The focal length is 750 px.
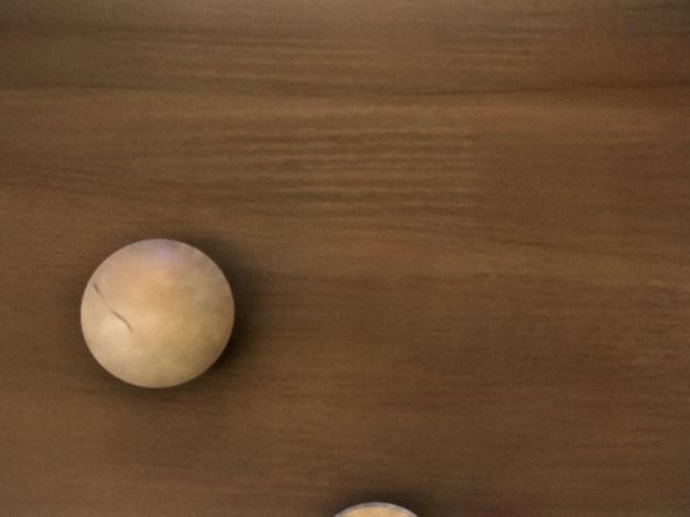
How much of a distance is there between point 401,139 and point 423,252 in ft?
0.126

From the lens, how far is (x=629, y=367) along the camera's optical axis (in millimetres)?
221

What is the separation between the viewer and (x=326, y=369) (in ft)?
0.740

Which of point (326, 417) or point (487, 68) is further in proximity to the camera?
point (487, 68)

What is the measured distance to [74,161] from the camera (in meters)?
0.246

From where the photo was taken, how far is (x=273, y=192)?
9.45 inches

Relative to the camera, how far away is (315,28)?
0.253m

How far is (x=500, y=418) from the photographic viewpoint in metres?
0.219

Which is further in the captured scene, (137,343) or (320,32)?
(320,32)

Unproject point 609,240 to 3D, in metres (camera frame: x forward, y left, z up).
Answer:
(0.231, -0.082, 0.006)

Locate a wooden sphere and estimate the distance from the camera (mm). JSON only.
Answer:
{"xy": [166, 302], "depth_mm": 191}

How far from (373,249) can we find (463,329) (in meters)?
0.037

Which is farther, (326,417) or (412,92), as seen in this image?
(412,92)

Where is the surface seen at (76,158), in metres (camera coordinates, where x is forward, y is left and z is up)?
(0.246, 0.088, 0.033)

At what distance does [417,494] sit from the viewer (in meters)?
0.215

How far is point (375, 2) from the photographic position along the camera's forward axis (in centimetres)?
25.5

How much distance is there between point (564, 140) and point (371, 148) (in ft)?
0.203

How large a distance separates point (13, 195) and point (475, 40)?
160 millimetres
